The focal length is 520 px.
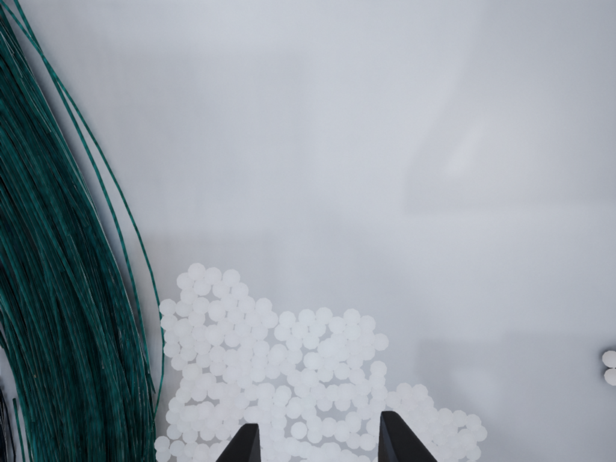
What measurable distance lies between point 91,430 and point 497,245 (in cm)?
15.1

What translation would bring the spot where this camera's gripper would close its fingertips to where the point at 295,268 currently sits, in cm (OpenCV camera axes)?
(-0.6, -3.1, 6.2)

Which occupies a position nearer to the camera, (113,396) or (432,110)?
(432,110)

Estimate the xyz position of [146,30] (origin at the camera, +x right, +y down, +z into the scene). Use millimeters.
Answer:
(-44, -55, 143)

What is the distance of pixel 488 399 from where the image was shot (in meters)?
0.186

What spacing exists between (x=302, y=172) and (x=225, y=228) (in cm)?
3.1

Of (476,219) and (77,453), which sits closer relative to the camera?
(476,219)

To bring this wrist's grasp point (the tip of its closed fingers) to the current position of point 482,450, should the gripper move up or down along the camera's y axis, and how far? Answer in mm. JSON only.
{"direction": "down", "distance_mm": 39}

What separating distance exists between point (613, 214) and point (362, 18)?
0.096m

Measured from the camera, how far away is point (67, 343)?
0.566 feet

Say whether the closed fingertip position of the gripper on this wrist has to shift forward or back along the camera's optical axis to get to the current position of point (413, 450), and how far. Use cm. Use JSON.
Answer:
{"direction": "back", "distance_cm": 2.2}

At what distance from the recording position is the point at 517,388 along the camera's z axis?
0.184 meters

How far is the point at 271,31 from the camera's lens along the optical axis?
5.61 inches

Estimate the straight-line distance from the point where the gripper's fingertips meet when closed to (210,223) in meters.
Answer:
0.080

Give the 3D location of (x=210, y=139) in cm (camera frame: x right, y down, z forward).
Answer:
(-2.9, -2.7, 15.4)

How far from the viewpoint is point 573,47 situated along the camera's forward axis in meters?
0.141

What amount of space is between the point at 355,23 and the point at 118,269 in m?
0.103

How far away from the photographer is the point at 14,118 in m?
0.145

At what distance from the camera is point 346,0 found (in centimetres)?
13.9

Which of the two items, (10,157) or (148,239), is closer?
(10,157)

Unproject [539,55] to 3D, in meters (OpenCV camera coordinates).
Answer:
(0.063, -0.048, 0.143)

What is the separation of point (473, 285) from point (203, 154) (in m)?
0.095

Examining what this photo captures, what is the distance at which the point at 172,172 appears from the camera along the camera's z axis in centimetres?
15.8

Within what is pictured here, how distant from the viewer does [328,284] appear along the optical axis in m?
0.171

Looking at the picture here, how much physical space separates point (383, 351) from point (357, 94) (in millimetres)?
87
